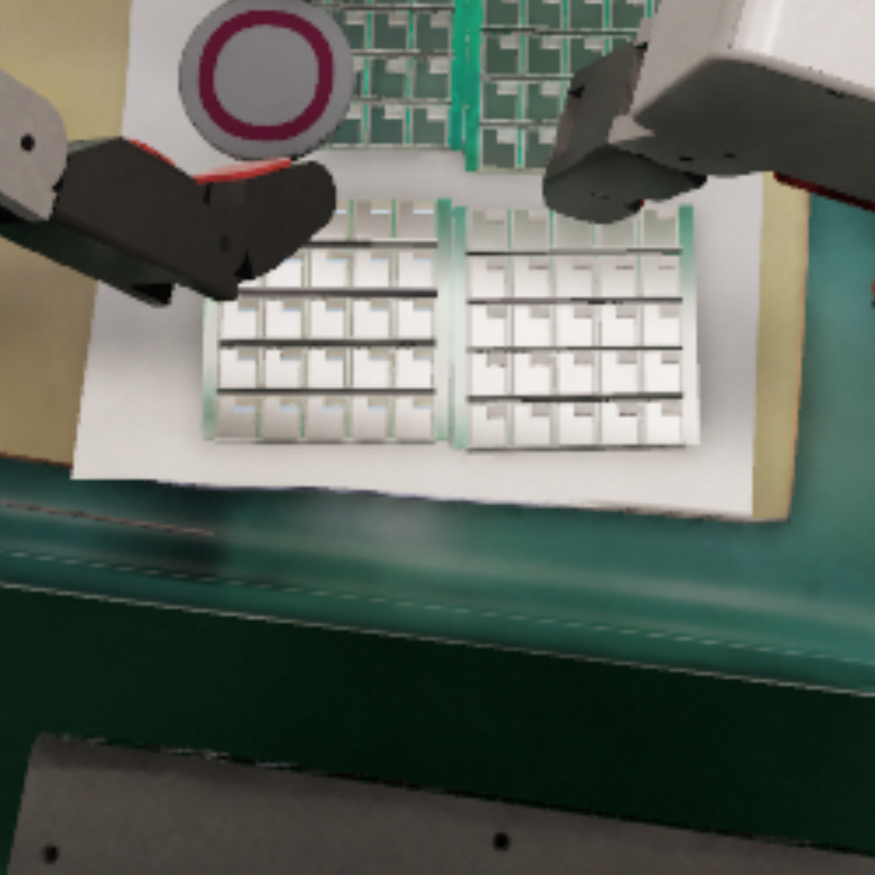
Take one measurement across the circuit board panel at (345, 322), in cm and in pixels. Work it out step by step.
Actual span ~ 10.4 cm
Opposite edges: (203, 322), (450, 322)
Span in the image = 450 - 203 = 247 px
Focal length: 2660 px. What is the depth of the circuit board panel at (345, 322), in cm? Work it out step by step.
Depth = focal length * actual span / span in the image = 2660 * 10.4 / 247 = 112.0 cm
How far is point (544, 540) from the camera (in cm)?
111.9
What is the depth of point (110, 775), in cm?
142.4
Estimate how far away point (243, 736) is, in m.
1.827
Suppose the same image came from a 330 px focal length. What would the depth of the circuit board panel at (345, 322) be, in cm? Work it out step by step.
Depth = focal length * actual span / span in the image = 330 * 10.4 / 247 = 13.9 cm
